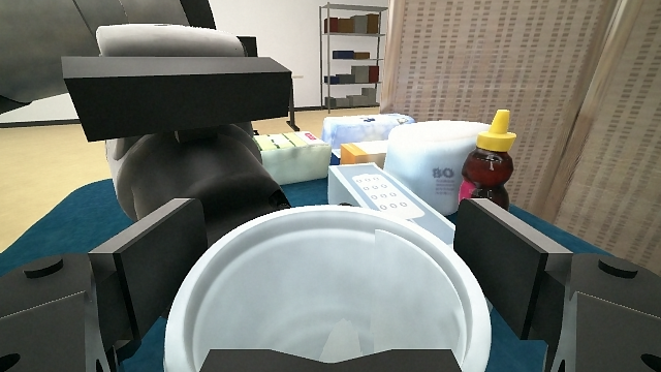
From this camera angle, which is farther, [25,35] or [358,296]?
[25,35]

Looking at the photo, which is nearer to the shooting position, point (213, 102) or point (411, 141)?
point (213, 102)

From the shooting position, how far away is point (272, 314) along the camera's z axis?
10.5cm

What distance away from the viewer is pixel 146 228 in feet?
0.224

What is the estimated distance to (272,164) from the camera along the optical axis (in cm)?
49.1

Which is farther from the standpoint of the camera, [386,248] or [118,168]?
[118,168]

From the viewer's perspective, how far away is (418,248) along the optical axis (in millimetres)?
89

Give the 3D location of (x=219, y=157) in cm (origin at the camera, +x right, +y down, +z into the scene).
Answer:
(-5.7, -1.5, 14.5)

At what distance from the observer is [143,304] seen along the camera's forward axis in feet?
0.211

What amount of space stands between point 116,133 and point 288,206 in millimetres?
87

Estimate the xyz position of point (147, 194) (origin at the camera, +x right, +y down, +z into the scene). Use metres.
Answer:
(-0.089, 0.004, 0.138)

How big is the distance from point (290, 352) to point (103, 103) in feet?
0.399

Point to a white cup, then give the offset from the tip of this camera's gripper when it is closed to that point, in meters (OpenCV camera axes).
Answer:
(247, 299), offset (-0.028, 0.026, -0.007)

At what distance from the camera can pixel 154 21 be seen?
16.3 cm

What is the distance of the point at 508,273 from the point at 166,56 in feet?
0.523

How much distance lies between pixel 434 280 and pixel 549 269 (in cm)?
3.2

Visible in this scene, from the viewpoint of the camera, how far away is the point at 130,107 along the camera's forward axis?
0.373 ft

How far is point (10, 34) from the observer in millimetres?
134
